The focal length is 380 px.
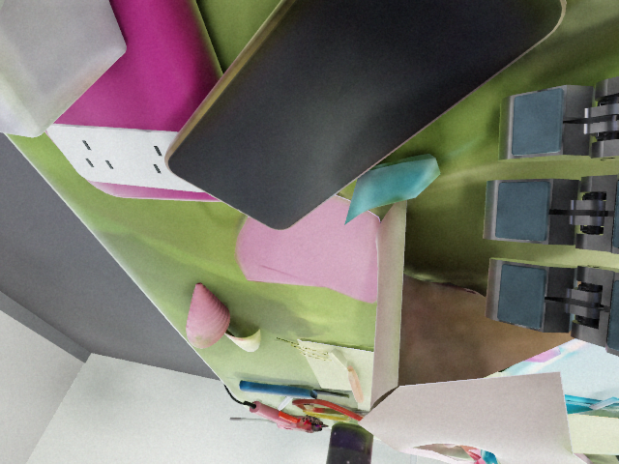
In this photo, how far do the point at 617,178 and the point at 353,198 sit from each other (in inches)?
4.12

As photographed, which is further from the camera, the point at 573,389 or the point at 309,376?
the point at 309,376

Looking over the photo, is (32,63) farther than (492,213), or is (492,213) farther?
(492,213)

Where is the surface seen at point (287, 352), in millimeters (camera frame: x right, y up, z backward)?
(-27, -148, -467)

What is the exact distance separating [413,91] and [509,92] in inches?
1.80

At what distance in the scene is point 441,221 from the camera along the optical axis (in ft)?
0.738

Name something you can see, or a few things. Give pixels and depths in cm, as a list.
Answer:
- beige curved paper (409,370): 19.0 cm
- utility knife (267,389): 59.7 cm
- pink hot glue gun (298,421): 72.0 cm
- pink ridged cone (199,331): 37.4 cm

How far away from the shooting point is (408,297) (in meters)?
0.232

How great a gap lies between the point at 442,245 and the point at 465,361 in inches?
2.93

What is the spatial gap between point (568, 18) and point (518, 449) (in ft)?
0.526

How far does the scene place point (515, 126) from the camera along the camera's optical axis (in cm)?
14.4

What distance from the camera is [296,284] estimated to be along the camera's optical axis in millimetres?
322

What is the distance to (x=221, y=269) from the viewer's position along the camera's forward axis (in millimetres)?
334

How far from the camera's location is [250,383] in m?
0.613

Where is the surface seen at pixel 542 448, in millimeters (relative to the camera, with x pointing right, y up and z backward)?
(85, -79, -138)

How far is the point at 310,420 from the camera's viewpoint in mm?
713

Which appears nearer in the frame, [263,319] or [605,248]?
[605,248]

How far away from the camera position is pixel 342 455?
0.655 metres
